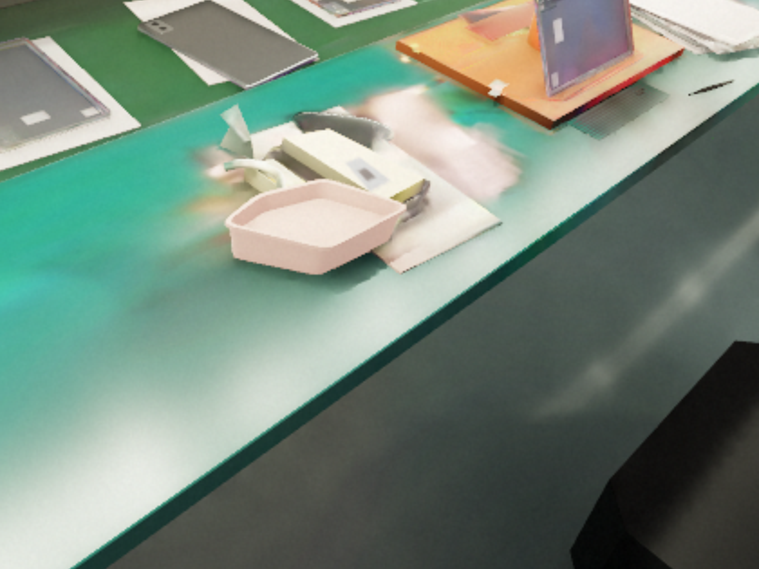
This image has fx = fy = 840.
Question: How long is the pink container located at x=308, y=226 please? (in centimeters)
Answer: 20 cm.

Question: Report the depth value at the pink container located at x=308, y=226. (in centimeters)
Answer: 93 cm.

